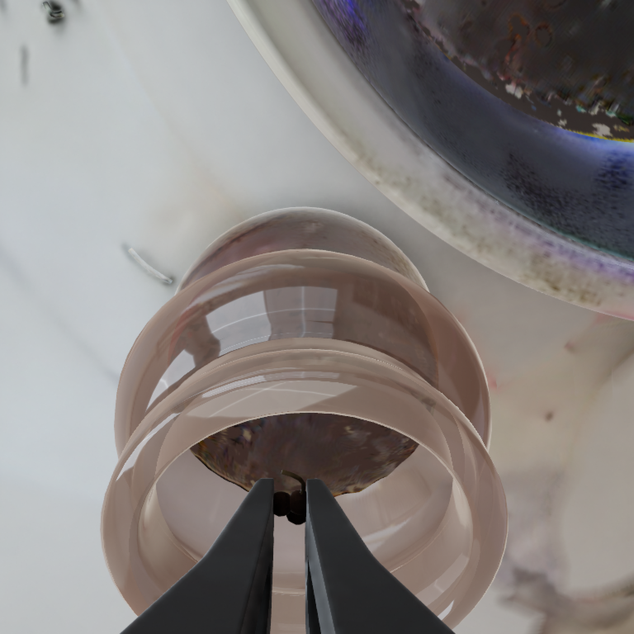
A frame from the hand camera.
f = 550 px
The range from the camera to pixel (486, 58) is 15.8 centimetres.
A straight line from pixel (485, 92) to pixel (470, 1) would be 2.6 centimetres long.
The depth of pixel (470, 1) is 15.4 centimetres.
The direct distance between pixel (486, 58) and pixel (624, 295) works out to 8.1 centimetres.
